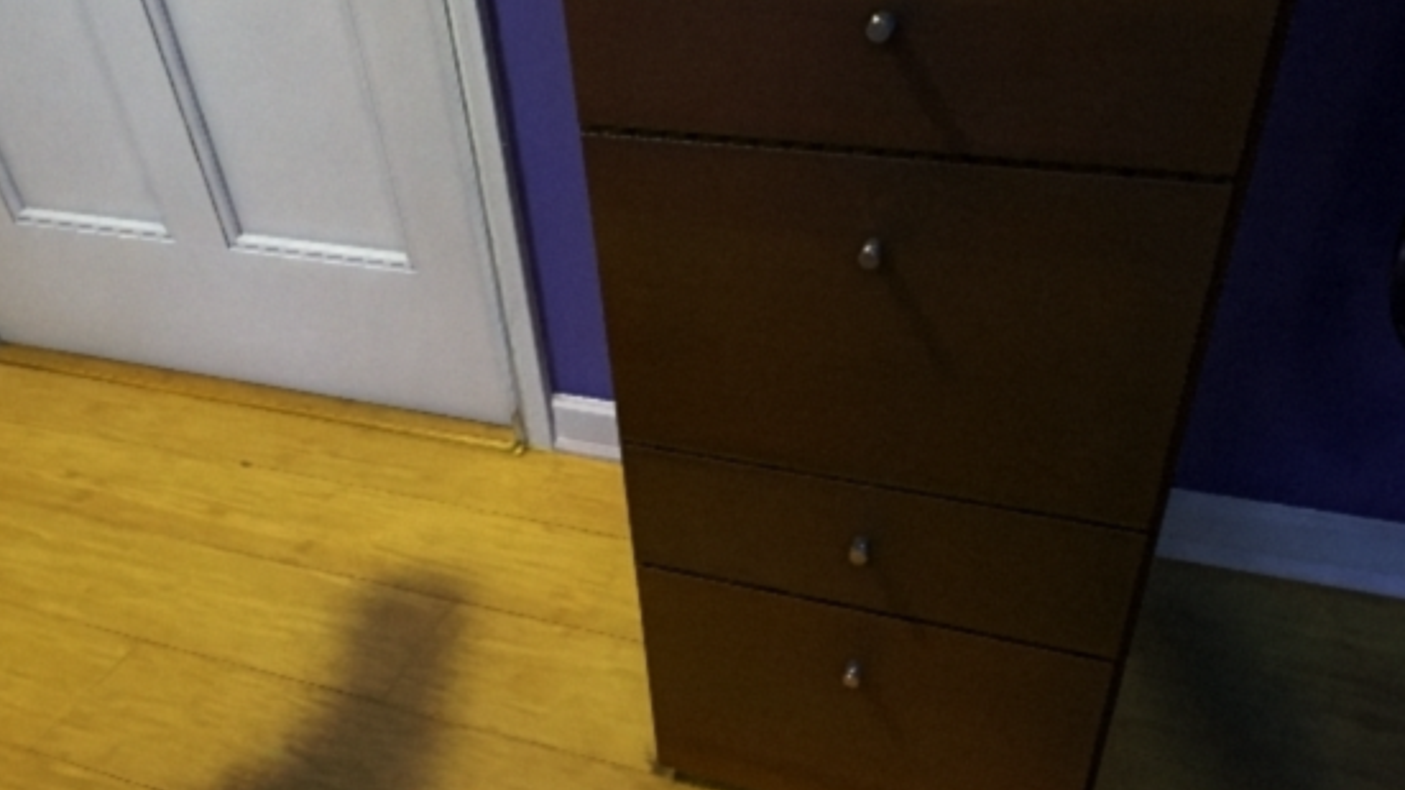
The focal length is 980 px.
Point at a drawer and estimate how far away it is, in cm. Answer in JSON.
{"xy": [1020, 712], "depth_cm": 70.5}
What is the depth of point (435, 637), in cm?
103.4
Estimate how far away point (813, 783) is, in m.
0.818
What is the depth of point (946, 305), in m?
0.554
